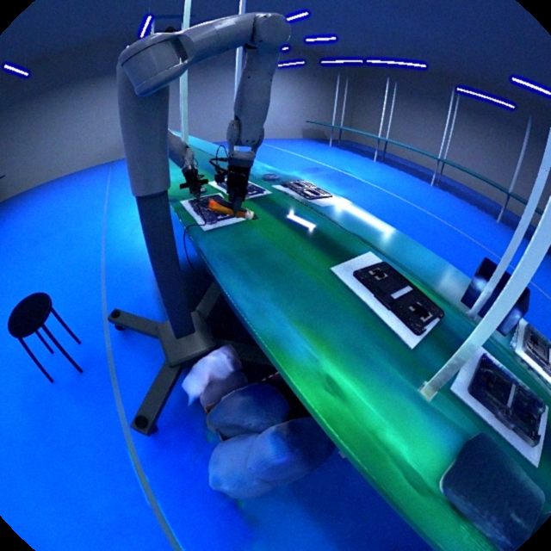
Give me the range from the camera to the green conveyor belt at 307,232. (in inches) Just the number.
37.7
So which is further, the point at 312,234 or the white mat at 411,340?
point at 312,234
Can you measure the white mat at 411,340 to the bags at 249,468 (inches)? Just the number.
21.0
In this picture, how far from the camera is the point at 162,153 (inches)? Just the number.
23.2
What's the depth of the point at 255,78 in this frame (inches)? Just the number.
19.3
